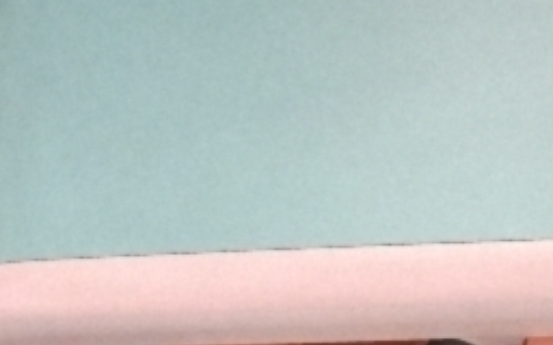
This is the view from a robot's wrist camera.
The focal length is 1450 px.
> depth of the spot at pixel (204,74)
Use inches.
Approximately 10.6 inches.
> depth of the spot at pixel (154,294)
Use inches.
Approximately 9.8 inches.
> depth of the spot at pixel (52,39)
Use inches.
Approximately 10.9 inches.
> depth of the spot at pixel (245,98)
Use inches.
Approximately 10.5 inches.
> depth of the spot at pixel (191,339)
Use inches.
Approximately 10.1 inches.
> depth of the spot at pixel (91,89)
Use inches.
Approximately 10.6 inches.
